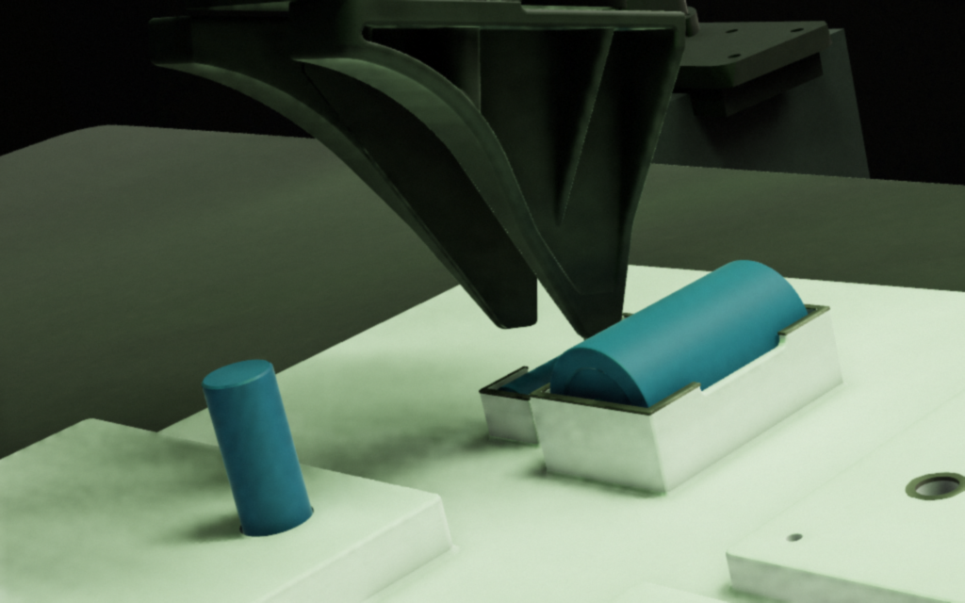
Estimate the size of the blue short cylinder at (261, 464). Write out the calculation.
Actual size ≈ 3.9 cm
Edge pixels: (233, 363), (281, 533)
Apparent size = √((281 - 233)² + (533 - 363)²) = 177 px
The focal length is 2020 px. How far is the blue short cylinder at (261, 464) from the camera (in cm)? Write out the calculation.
Depth = focal length × actual size / apparent size = 2020 × 3.9 / 177 = 44.5 cm
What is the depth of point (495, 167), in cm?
45.2
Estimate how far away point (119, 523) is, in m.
0.47
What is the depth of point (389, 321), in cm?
62.4
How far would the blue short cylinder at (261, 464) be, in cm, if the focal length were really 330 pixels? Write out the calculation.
Depth = focal length × actual size / apparent size = 330 × 3.9 / 177 = 7.3 cm
